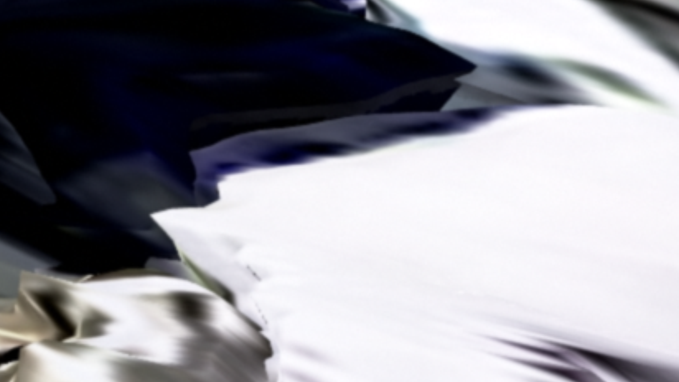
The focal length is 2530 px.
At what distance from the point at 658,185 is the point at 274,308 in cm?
40.7

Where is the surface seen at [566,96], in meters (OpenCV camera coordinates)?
(0.202, -0.085, 2.263)

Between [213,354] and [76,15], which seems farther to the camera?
[76,15]

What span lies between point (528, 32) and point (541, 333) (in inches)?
15.99

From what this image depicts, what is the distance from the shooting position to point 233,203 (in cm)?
212.9

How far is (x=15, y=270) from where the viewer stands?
212.1cm

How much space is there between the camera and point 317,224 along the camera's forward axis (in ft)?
6.903

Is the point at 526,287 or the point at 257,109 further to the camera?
the point at 257,109

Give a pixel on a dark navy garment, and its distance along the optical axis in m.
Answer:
(165,18), 2.268 m

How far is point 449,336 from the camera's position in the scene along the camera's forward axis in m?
1.889

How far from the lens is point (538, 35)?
2.261m

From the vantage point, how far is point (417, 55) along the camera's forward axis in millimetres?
2255

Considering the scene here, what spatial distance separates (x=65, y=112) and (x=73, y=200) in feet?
0.257

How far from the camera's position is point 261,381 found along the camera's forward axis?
1970 millimetres

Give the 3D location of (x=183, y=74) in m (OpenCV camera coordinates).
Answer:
(-0.136, -0.101, 2.210)

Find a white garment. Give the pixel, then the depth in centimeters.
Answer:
(421,302), 196.9 centimeters

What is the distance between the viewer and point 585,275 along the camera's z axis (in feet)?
6.861

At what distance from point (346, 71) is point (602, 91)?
229 mm
